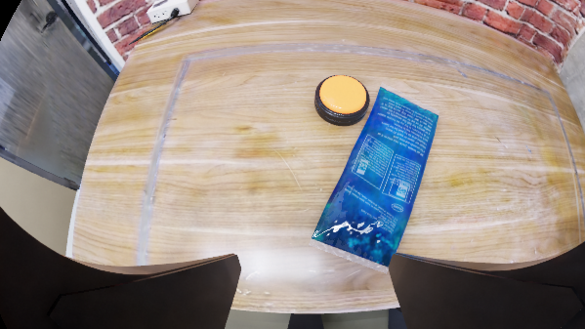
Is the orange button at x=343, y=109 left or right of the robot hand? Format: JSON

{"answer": "right"}

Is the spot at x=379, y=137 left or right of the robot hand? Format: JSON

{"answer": "right"}

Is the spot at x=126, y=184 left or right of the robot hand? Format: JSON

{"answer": "left"}

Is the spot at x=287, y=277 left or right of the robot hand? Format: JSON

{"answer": "left"}

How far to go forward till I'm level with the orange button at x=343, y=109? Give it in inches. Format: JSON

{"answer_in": 10.5}

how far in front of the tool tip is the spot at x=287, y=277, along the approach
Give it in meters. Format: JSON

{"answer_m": 0.116}

